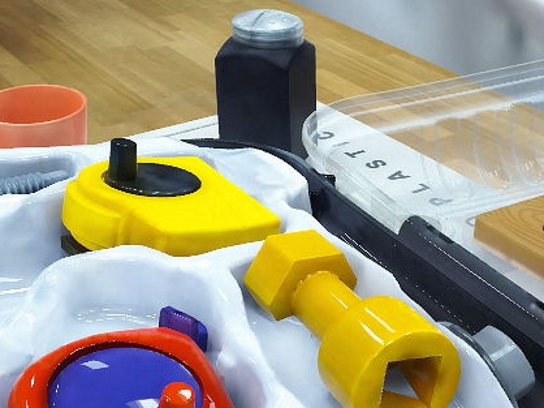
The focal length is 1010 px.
Input: Not the pixel distance, the real one: how far is the grey nut at (491, 352) from the point at (251, 107), in meters?
Output: 0.220m
Input: Need to know the nearer one: the point at (139, 144) or the grey nut at (491, 352).
Output: the grey nut at (491, 352)
Input: checking depth order, the point at (251, 107) or the point at (109, 211) nearer the camera?
Output: the point at (109, 211)
Input: Which is at a greater distance from the camera, the point at (512, 398) or the point at (302, 184)?
Output: the point at (302, 184)
Input: From this vantage point, how far off is the point at (371, 237), in meters?
Output: 0.323m
